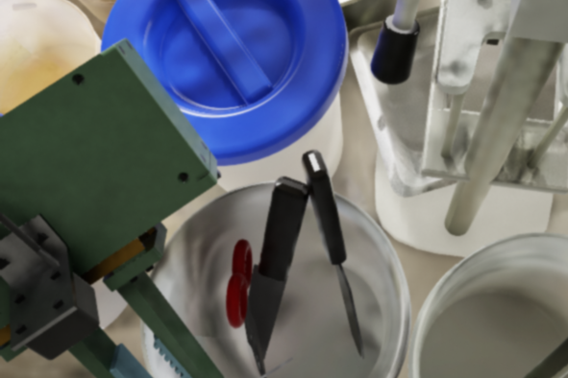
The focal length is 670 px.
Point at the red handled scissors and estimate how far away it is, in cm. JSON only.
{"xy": [233, 298], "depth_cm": 48.4}
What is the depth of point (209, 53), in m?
0.499
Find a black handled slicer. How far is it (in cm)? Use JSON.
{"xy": [268, 295], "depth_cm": 54.4}
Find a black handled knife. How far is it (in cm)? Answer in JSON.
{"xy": [316, 185], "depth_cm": 40.1}
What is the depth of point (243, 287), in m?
0.512
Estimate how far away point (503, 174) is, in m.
0.477
